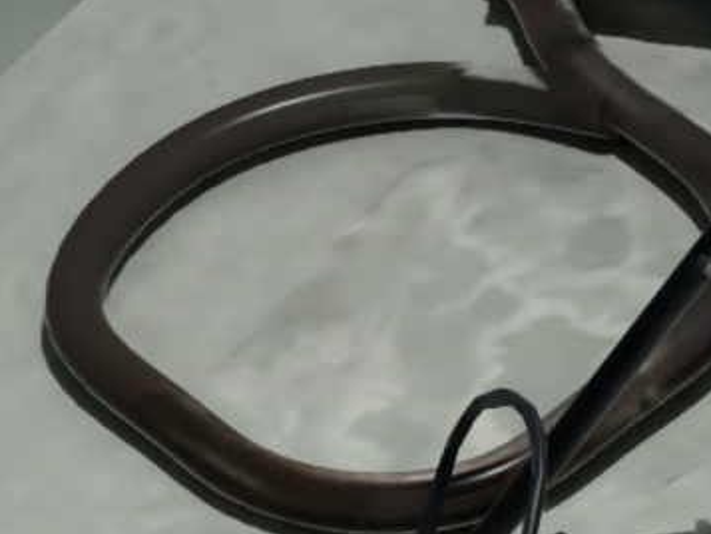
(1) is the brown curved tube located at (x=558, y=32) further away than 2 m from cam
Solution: Yep.
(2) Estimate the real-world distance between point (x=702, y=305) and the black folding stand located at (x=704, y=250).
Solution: Approximately 0.19 m.
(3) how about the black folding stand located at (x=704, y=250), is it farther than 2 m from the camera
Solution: Yep.
